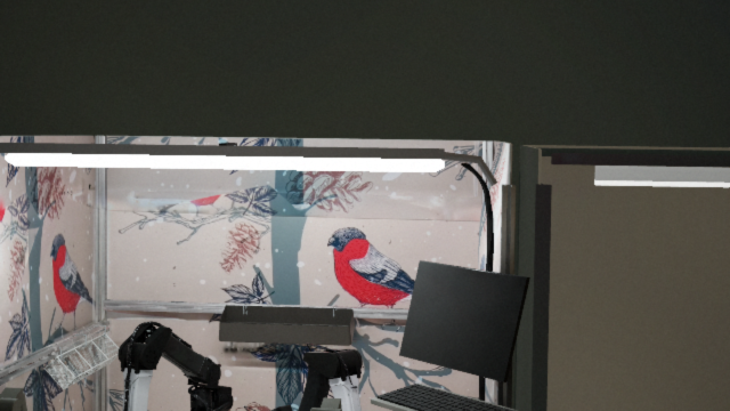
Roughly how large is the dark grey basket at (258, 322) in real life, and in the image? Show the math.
Physical size ≈ 40.7 cm
Edge pixels: (219, 322), (354, 325)
Size in pixels = √((354 - 219)² + (325 - 322)²) = 135 px
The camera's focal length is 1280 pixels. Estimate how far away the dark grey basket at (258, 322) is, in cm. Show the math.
Depth = focal length · physical size / size in pixels = 1280 · 40.7 / 135 = 385.9 cm
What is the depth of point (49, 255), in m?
3.634
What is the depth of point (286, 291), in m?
4.004
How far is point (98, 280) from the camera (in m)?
4.007
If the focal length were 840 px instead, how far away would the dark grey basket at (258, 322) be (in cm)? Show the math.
Depth = focal length · physical size / size in pixels = 840 · 40.7 / 135 = 253.2 cm
